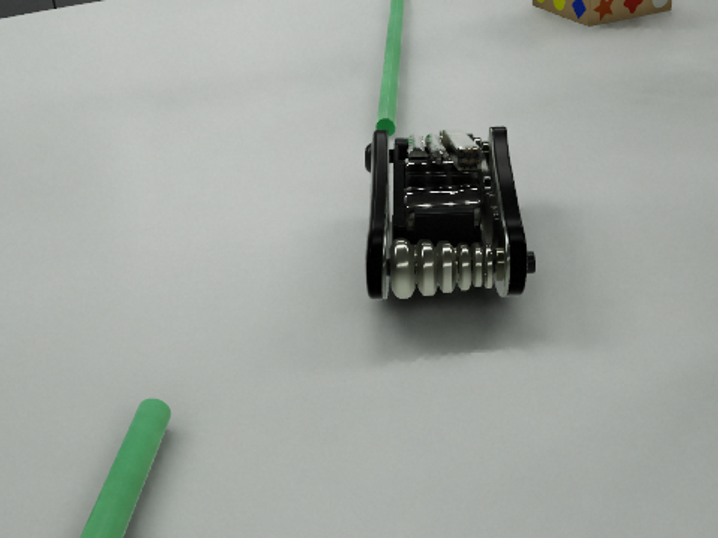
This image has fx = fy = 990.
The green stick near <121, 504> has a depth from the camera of 8.0 inches.
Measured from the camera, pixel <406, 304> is 11.0 inches away.
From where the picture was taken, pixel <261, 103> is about 17.3 inches away.
